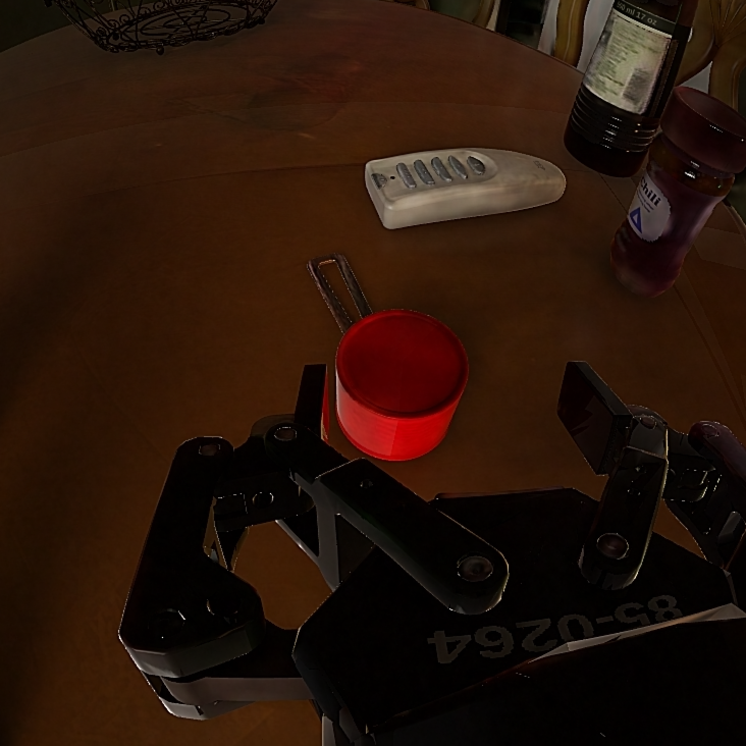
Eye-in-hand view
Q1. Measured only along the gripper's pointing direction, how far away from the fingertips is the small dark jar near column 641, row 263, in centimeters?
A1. Roughly 8.3 centimeters

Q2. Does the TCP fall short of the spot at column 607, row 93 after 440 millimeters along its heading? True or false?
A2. False

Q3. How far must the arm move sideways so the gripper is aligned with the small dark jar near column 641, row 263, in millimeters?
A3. Right: 128 millimeters

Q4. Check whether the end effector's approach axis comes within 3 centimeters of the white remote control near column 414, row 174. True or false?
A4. False

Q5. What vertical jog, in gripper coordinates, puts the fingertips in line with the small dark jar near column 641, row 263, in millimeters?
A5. Up: 24 millimeters

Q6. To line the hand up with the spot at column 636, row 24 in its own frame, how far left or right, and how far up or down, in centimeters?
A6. Right: 15.2 centimeters and up: 17.5 centimeters

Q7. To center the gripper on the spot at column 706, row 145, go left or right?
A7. Right

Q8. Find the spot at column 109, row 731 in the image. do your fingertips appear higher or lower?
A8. Higher

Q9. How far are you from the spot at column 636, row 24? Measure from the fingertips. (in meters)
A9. Roughly 0.275 meters

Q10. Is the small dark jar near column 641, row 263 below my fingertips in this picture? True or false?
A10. False

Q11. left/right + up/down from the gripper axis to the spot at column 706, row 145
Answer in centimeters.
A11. Right: 12.5 centimeters and up: 9.4 centimeters

